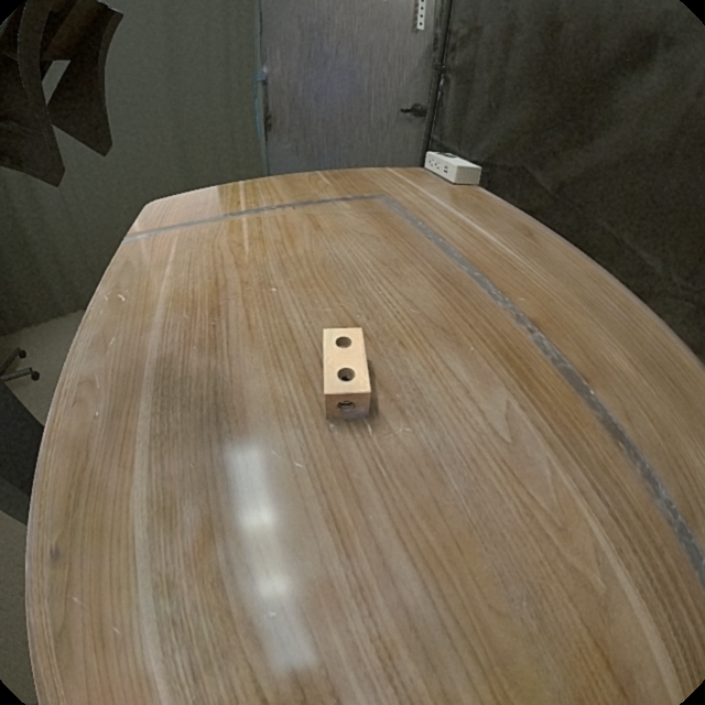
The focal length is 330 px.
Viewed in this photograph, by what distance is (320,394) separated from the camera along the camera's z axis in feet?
0.786

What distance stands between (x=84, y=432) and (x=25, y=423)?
1.189ft

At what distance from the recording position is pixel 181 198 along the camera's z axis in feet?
1.885

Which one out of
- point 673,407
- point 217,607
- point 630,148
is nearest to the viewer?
point 217,607

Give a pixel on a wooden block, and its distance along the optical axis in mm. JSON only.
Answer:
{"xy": [343, 390], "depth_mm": 205}

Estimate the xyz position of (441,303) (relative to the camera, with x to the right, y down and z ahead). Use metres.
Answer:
(0.089, -0.049, 0.322)

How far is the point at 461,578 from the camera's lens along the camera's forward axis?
148 millimetres

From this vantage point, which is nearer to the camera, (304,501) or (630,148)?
(304,501)

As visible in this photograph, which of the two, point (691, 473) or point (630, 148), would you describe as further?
point (630, 148)

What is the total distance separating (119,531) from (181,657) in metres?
0.089

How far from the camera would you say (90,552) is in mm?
138

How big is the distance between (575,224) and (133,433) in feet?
2.225

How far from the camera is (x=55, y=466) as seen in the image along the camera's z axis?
0.575 feet

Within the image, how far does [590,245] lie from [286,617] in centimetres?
62.9

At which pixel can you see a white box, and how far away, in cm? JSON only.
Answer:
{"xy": [441, 165], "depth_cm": 65.7}

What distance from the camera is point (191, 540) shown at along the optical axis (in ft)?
0.519

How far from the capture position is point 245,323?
29.4 cm

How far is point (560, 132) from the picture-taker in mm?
420

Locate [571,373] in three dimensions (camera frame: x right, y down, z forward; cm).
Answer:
(20.0, 2.0, 25.7)
